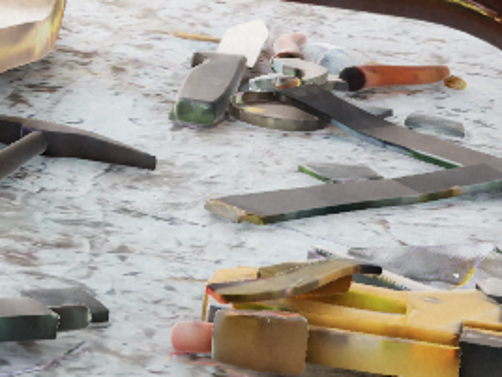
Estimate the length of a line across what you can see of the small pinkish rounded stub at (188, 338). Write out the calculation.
Actual size ≈ 2.1 cm
Endpoints: (170, 338), (211, 338)
Apparent size = 211 - 170 = 41 px
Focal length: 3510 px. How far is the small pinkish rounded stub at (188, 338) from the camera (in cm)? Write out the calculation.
Depth = focal length × actual size / apparent size = 3510 × 2.1 / 41 = 179.8 cm
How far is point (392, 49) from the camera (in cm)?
251.3
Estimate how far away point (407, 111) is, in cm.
234.3
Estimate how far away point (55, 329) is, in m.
1.776
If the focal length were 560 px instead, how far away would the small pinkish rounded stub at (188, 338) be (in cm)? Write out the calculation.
Depth = focal length × actual size / apparent size = 560 × 2.1 / 41 = 28.7 cm
